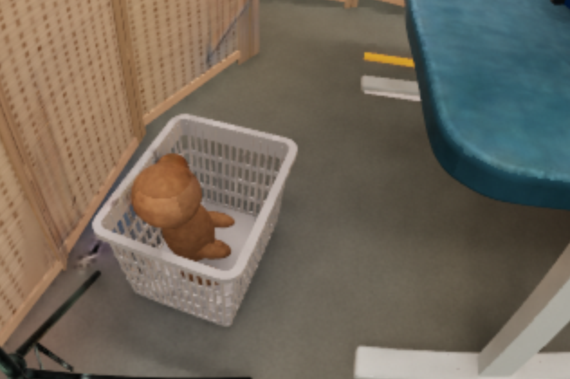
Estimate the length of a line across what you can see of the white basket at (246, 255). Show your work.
Physical size ≈ 42.7 cm
Edges: (153, 299), (224, 123)
Size in the image = sqrt((224 - 153)^2 + (299 - 123)^2) = 190 px
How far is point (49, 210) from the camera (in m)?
0.971
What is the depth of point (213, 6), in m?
1.462
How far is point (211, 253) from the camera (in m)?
0.894
